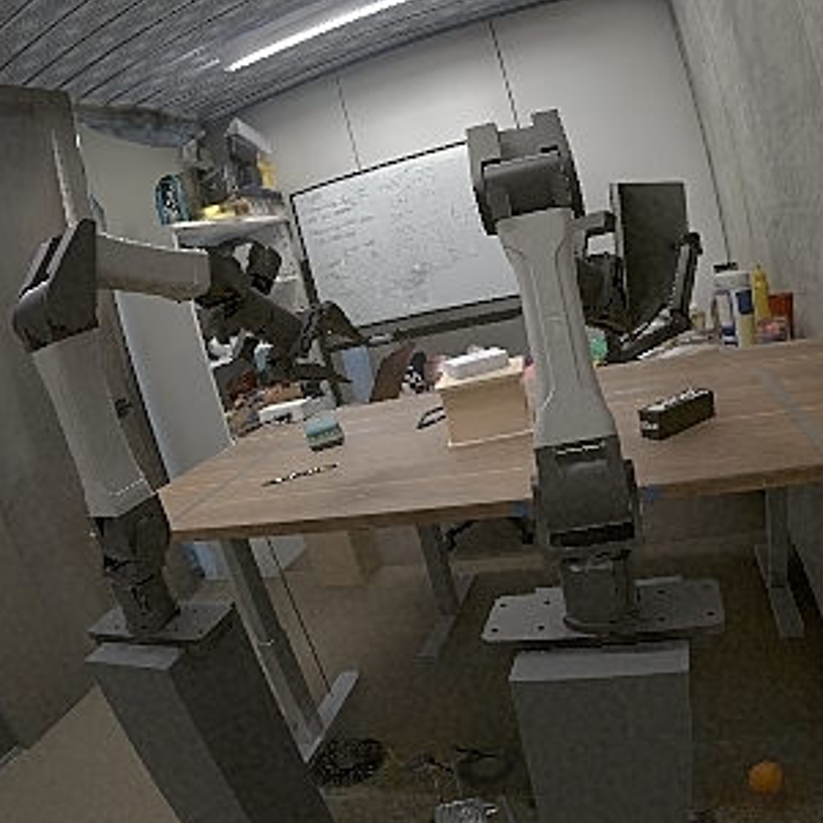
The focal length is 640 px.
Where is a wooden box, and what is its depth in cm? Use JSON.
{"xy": [471, 425], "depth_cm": 108.1}
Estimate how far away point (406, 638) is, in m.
2.163
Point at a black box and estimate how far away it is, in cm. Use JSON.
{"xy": [693, 406], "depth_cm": 91.3}
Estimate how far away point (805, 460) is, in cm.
70.7
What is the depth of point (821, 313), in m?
1.351
